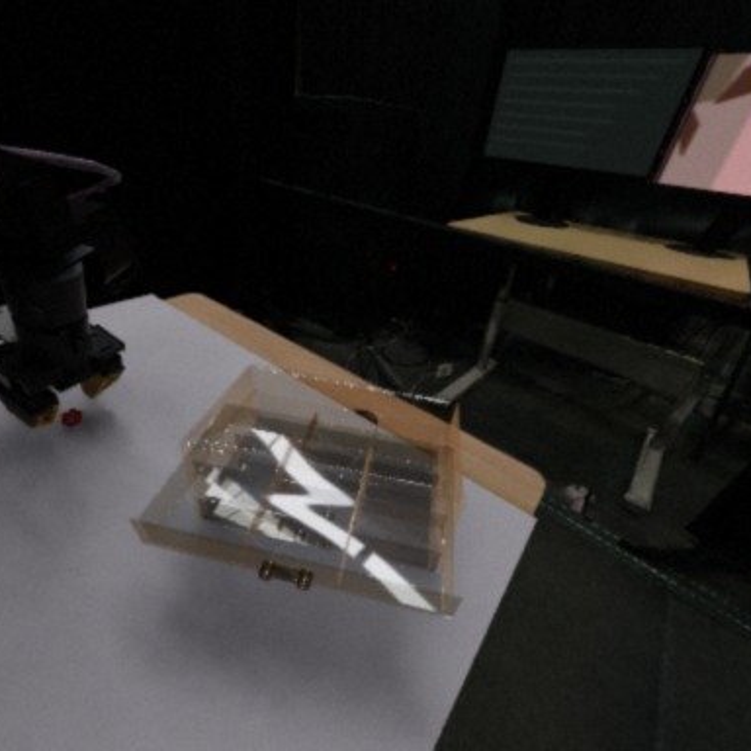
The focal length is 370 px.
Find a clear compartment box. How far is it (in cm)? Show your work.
Pixel: (263, 482)
Endpoints: (182, 457), (461, 511)
Span in pixels = √((461 − 182)² + (511 − 457)²) = 284 px
True span ≈ 22.6 cm
Distance from the camera = focal length × true span / span in pixels = 370 × 22.6 / 284 = 29.4 cm
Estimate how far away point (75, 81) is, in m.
1.192
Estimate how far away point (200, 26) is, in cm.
151.1
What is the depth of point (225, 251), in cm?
203.0
